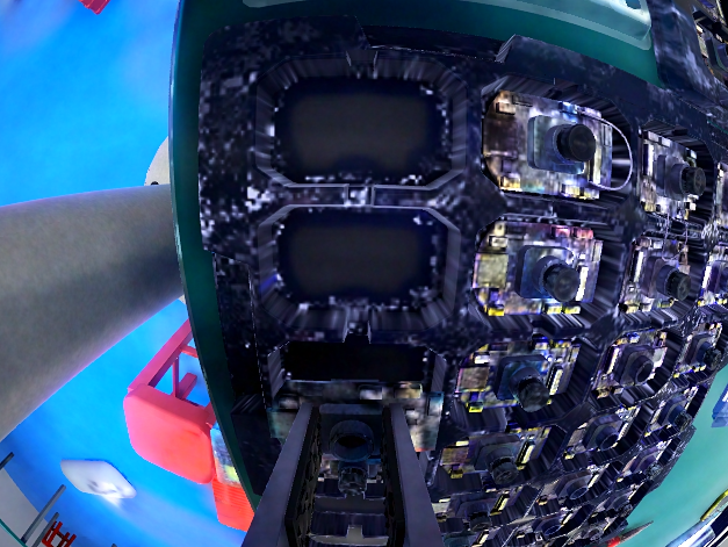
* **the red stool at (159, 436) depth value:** 64.5 cm.
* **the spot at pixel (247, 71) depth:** 9.5 cm.
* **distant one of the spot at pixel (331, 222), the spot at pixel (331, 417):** The spot at pixel (331, 222).
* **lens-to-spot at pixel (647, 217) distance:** 10.8 cm.
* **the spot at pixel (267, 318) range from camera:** 12.2 cm.
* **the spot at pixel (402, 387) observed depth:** 10.9 cm.
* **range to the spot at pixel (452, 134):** 11.6 cm.
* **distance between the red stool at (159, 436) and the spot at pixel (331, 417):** 82.7 cm.
